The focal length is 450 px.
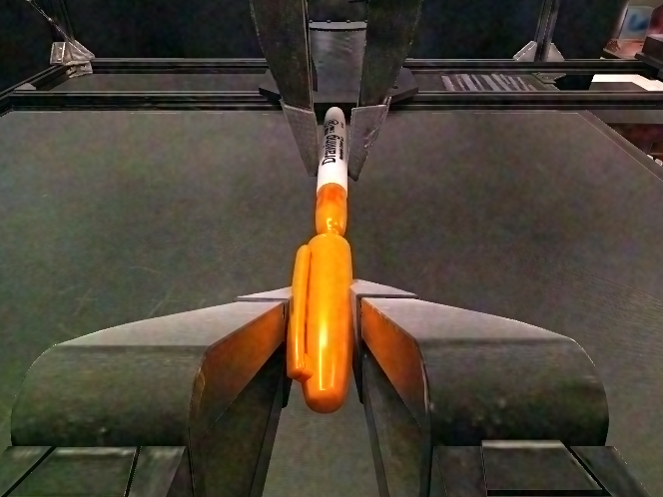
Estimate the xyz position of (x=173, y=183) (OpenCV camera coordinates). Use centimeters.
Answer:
(-14.6, -6.2, 41.8)

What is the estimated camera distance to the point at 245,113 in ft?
1.86

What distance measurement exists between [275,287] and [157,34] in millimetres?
618

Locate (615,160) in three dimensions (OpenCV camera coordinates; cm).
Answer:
(28.9, -9.1, 45.0)

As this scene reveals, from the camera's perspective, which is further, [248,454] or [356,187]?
[356,187]

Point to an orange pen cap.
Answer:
(318,355)

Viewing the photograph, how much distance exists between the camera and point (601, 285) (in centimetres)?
30.0

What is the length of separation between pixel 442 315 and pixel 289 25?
0.437 feet

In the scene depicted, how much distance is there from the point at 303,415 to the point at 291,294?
0.459 ft

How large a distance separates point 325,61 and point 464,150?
19.7 cm

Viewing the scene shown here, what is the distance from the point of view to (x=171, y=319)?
2.99 inches

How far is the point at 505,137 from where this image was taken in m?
0.50

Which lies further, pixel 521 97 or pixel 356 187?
pixel 521 97

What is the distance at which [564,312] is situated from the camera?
281 mm

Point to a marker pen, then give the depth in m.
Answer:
(331, 167), 0.177 m

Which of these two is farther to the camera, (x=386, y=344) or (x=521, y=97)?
(x=521, y=97)

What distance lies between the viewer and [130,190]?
1.338 feet

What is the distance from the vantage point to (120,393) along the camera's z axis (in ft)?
0.17

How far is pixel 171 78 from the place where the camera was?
27.35 inches
